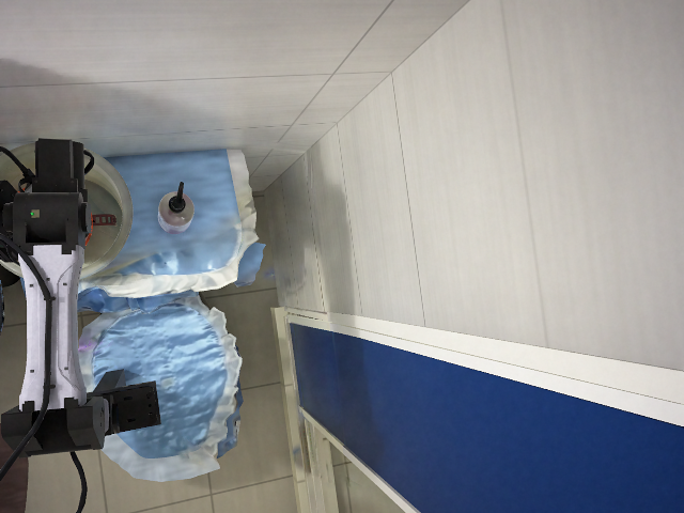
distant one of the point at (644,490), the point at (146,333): The point at (146,333)
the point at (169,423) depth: 154 centimeters
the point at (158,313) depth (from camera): 154 centimeters
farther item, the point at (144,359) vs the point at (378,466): The point at (144,359)
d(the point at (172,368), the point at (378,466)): 61 centimeters
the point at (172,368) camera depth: 154 centimeters
